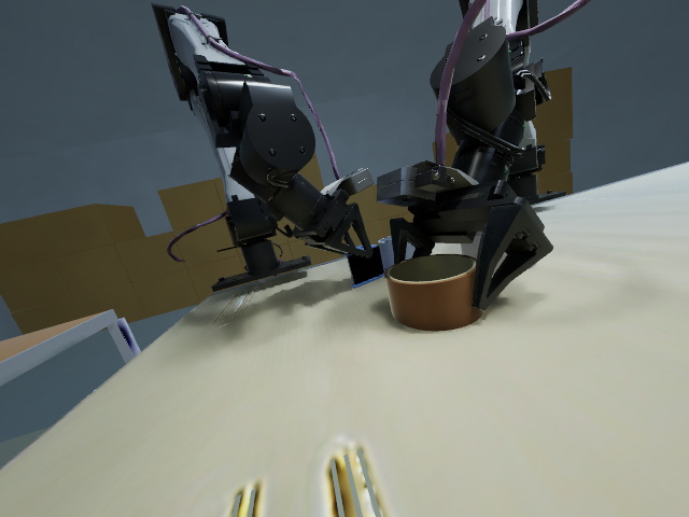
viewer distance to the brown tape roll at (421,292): 17.9cm
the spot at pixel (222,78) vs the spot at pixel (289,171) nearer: the spot at pixel (289,171)
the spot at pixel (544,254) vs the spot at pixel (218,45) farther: the spot at pixel (218,45)
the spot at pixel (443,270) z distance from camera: 24.5cm
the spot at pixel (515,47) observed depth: 23.8cm
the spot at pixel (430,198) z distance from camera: 19.1cm
